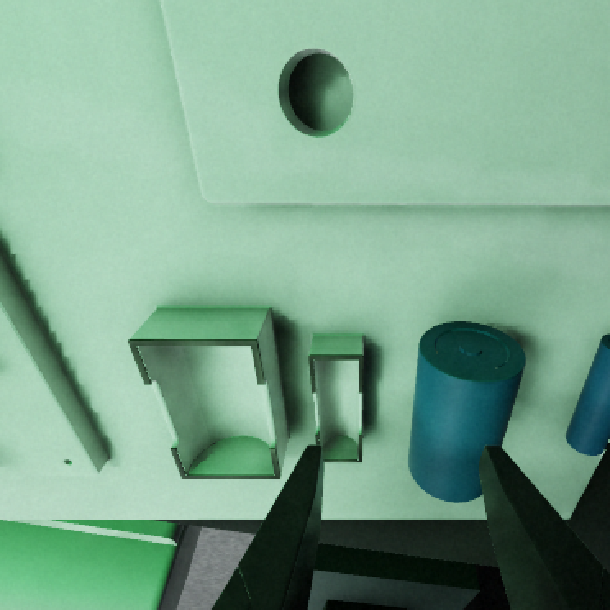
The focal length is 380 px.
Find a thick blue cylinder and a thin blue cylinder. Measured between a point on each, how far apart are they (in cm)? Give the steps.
Thick blue cylinder: pixel (466, 387), depth ≈ 10.9 cm
Thin blue cylinder: pixel (604, 412), depth ≈ 14.0 cm
Gap across the image ≈ 6.0 cm
Depth gap = 14.0 − 10.9 = 3.1 cm
Total distance = √(gap across the image² + depth gap²) = √(6.0² + 3.1²) = 6.8 cm
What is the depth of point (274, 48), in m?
0.082
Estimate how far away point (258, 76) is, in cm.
8.4
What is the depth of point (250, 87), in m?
0.085
